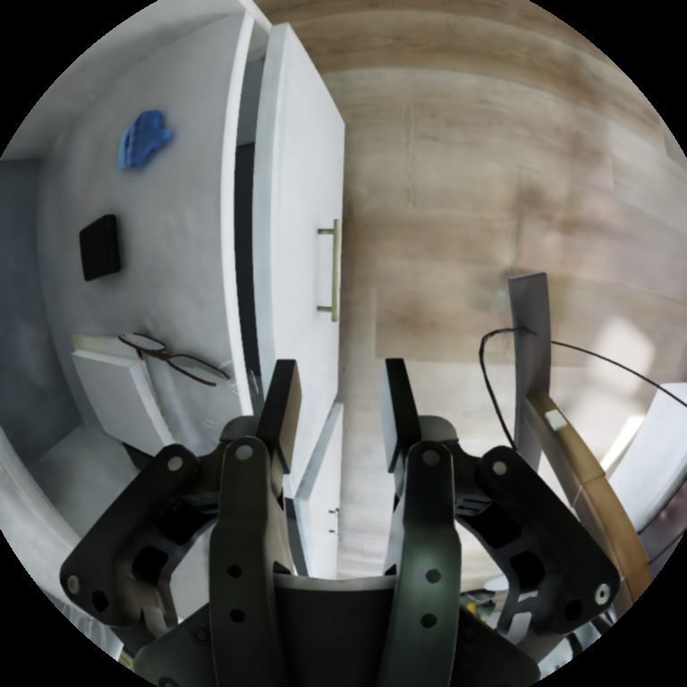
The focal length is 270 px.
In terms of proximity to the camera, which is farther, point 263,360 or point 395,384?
point 263,360

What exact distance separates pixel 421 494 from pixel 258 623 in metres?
0.043

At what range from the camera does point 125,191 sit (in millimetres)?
163

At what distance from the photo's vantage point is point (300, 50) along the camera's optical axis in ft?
0.477

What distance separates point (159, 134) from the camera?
13.1 cm

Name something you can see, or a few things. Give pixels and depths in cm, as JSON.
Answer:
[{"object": "white rectangular block", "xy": [125, 418], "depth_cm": 24.1}, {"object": "brown spectacles", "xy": [236, 375], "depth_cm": 18.5}]

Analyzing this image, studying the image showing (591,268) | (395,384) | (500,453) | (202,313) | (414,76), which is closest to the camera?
(500,453)

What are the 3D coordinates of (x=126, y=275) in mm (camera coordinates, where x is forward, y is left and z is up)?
(194, 209, 66)

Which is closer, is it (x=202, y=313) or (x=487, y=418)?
(x=202, y=313)

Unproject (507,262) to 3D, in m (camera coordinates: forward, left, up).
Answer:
(0.483, -0.351, 0.173)

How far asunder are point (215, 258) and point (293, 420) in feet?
0.467

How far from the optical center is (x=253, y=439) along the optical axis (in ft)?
0.210

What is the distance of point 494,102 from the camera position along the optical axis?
34.8 centimetres

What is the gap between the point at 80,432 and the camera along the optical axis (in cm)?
32.4

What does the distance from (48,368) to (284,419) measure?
1.829ft

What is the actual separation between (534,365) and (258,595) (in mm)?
606

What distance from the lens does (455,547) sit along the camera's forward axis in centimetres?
3.7

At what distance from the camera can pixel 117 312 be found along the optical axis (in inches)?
8.43
